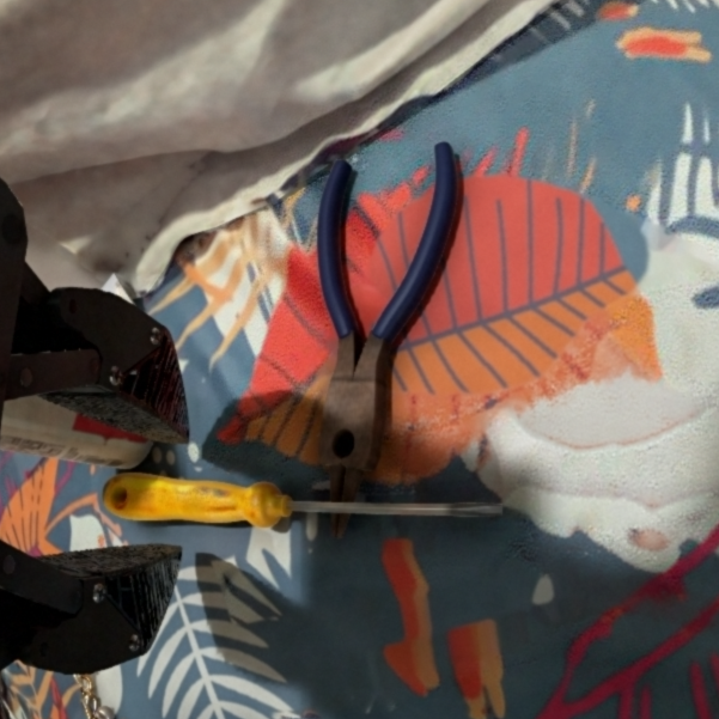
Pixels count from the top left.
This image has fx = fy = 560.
### Would you say the pliers at <349, 434> or the surface at <12, 495> is farther from the camera?
the surface at <12, 495>

### What's the camera depth reading for the yellow handled screwdriver at <257, 504> in mm? Don't use digits.
one hundred sixty-nine millimetres

### From the camera's point of view, is the surface at <286, 329> or the surface at <548, 677> farther away?
the surface at <286, 329>

### Quick one: depth of the surface at <639, 530> in mm? Don't use digits.
one hundred twenty-seven millimetres

